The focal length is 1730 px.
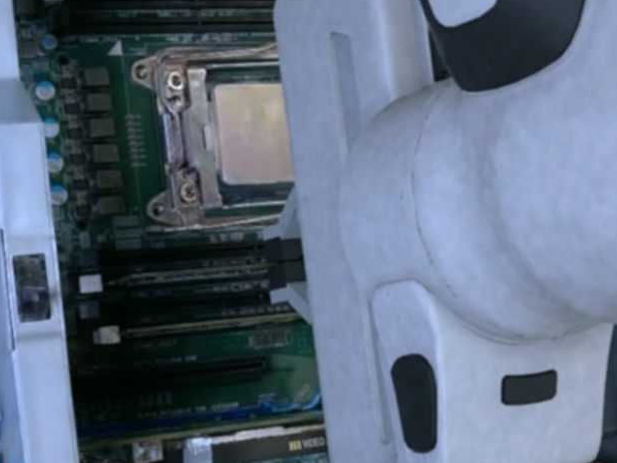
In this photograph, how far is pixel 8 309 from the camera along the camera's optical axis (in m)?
0.510

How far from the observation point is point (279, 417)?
66.1cm

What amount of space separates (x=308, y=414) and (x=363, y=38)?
6.07 inches

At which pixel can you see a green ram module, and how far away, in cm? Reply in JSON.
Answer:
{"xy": [260, 319], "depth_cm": 68.7}

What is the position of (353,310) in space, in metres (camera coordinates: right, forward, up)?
(0.016, 0.605, -0.028)

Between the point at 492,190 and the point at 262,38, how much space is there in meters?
0.270

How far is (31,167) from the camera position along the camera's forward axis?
0.518 metres

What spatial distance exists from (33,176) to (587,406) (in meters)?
0.192

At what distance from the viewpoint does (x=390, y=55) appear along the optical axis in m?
0.580

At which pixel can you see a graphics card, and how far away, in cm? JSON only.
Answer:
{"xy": [261, 436], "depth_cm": 63.0}

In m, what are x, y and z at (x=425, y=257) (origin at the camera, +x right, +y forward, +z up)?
(0.035, 0.521, -0.008)

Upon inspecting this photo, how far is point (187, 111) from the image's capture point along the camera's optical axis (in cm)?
70.6

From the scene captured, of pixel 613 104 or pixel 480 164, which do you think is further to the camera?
pixel 480 164

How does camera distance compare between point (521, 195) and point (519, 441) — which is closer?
point (521, 195)

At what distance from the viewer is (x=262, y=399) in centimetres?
71.2

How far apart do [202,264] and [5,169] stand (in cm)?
20.1

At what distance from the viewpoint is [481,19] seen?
0.469 m

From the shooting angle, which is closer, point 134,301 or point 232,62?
point 134,301

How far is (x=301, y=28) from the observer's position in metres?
0.624
